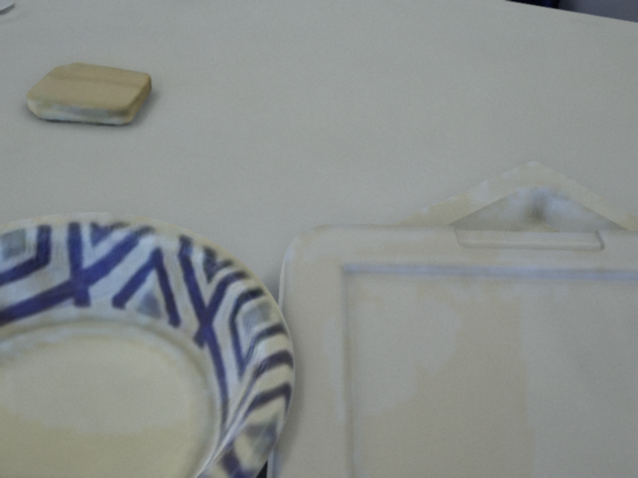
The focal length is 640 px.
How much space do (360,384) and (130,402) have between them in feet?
0.276

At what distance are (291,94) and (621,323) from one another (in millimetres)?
282

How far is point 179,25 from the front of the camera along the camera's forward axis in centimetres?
54.0

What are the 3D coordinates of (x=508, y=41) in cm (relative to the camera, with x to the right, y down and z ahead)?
(16.8, -17.5, 56.4)

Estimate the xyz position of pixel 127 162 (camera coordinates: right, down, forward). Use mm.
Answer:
(-109, -44, 362)

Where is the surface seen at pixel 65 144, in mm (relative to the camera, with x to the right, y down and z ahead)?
(-149, -55, 373)

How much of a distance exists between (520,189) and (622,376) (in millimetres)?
121

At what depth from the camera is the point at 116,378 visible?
237 millimetres

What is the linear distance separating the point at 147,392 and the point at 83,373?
0.026 meters

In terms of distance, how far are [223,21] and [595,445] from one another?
46.9cm

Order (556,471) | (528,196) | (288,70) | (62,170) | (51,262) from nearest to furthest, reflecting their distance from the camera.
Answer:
1. (556,471)
2. (51,262)
3. (528,196)
4. (62,170)
5. (288,70)

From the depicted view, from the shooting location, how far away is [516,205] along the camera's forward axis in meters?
0.316

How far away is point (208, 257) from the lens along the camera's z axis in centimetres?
23.7

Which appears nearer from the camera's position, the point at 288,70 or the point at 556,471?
the point at 556,471

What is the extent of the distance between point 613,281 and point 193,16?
43.7 centimetres

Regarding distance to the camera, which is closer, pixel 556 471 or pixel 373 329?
pixel 556 471

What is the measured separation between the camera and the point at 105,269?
0.250 meters

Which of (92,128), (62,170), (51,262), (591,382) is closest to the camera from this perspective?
(591,382)

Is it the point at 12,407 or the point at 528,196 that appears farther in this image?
the point at 528,196

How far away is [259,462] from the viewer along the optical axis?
0.181 meters

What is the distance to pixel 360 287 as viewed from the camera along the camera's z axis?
0.246 m

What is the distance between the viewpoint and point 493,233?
26.9 centimetres

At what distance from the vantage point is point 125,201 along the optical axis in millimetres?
332
